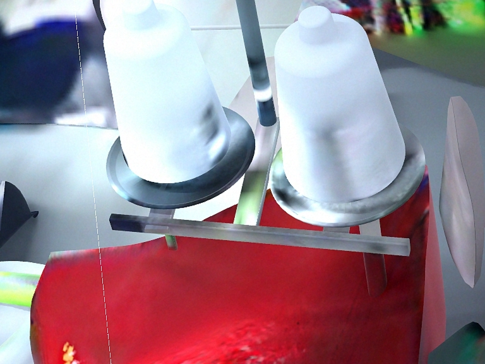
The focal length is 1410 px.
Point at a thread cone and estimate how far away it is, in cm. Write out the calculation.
Position in the image: (159, 141)
Edge pixels: (113, 98), (211, 80)
Size in the image = √((211 - 113)² + (98 - 80)²) = 100 px
Real size ≈ 8.5 cm
Depth = focal length · real size / size in the image = 1410 · 8.5 / 100 = 119.8 cm
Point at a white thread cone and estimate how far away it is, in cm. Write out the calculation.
Position in the image: (351, 160)
Edge pixels: (279, 121), (385, 86)
Size in the image = √((385 - 279)² + (121 - 86)²) = 112 px
Real size ≈ 9.0 cm
Depth = focal length · real size / size in the image = 1410 · 9.0 / 112 = 113.3 cm
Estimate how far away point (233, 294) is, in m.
1.30
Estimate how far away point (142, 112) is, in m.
1.18
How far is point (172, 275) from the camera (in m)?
1.28
